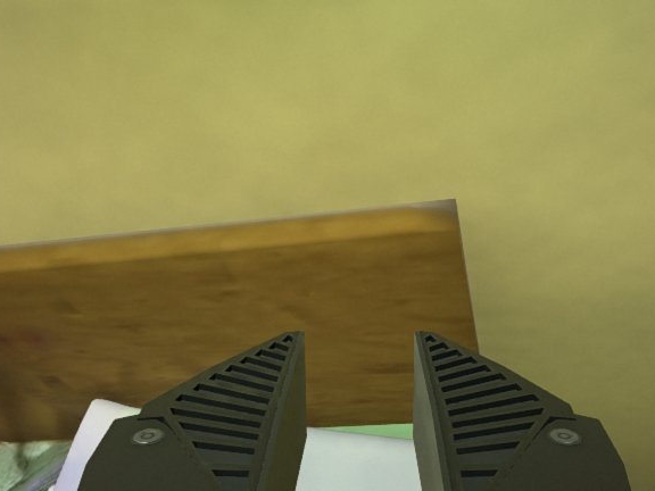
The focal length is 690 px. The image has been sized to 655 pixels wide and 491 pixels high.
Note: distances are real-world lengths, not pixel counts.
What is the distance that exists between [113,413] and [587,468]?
34.5 cm

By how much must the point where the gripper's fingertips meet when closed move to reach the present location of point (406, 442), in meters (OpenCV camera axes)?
(0.033, 0.068, 0.189)

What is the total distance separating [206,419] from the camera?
12.5cm

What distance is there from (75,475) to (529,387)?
33.0 cm

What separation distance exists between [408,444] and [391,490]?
0.078ft

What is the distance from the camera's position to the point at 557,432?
11.5cm

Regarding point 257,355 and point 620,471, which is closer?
point 620,471

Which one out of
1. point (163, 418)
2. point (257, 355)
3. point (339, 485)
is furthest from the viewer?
point (339, 485)

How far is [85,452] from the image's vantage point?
396 mm

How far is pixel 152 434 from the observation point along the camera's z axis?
0.387 feet

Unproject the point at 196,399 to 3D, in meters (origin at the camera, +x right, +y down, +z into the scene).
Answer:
(-0.025, 0.029, 0.131)

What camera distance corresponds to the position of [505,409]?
0.403 feet

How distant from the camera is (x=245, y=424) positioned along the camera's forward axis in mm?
122

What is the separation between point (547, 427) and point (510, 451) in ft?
0.033

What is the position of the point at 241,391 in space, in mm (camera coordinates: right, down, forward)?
(-16, 28, 133)

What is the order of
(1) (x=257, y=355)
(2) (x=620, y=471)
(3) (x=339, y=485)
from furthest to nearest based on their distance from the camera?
(3) (x=339, y=485), (1) (x=257, y=355), (2) (x=620, y=471)

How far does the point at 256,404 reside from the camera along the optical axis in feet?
0.418

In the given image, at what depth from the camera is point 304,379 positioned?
6.35 inches

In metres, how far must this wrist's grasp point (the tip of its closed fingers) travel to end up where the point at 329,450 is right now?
0.208

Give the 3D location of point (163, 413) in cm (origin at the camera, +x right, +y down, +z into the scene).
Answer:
(-2.9, 3.0, 12.5)

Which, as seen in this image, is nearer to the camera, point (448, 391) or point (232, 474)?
point (232, 474)

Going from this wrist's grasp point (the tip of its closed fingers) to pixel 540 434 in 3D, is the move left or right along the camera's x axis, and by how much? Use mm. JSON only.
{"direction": "right", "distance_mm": 28}

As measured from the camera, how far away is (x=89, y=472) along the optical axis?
4.24 inches

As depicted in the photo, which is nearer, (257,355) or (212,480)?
(212,480)

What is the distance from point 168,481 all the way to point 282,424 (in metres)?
0.026

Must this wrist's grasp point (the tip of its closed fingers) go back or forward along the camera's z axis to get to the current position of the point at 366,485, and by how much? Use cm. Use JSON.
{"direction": "forward", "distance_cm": 18.1}
